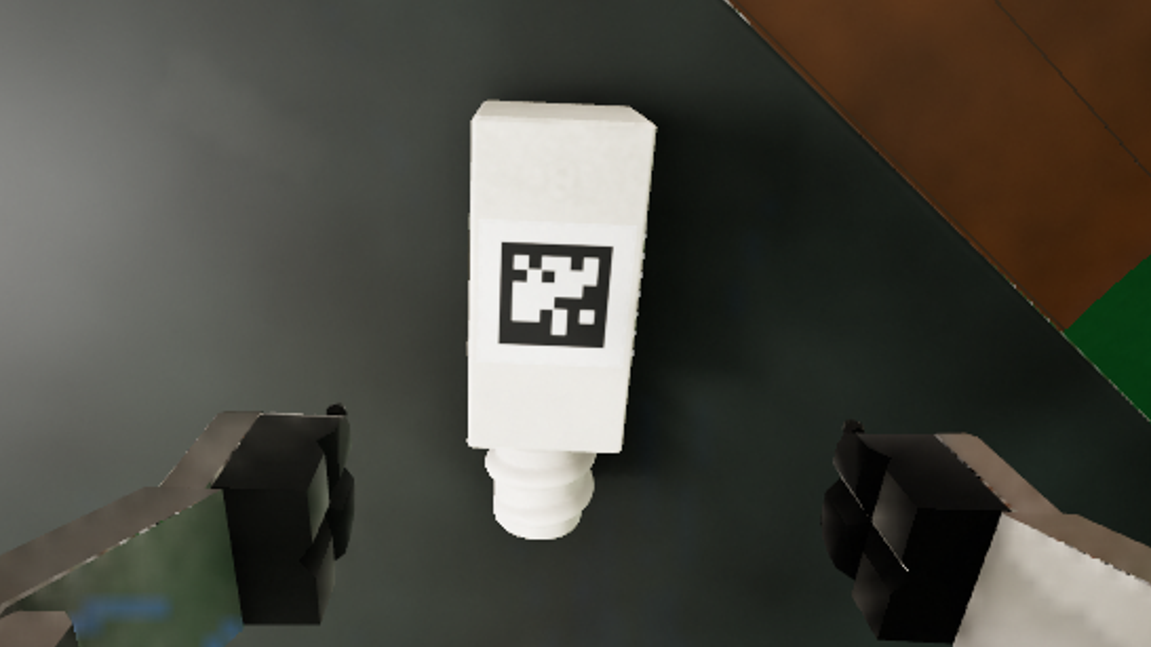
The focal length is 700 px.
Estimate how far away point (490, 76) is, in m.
0.139
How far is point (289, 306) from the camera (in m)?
0.158
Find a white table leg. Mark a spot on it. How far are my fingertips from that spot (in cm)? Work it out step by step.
Where the fingertips would meet: pixel (592, 469), depth ≈ 8.9 cm
White table leg: pixel (572, 234), depth ≈ 12.0 cm
Forward = object depth − fingertip depth = 12.0 − 8.9 = 3.1 cm
Right of the fingertips ≈ 0.0 cm
Down from the fingertips ≈ -3.3 cm
Total distance = √(forward² + right² + down²) = √(3.1² + 0.0² + (-3.3)²) = 4.5 cm
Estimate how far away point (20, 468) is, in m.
0.174
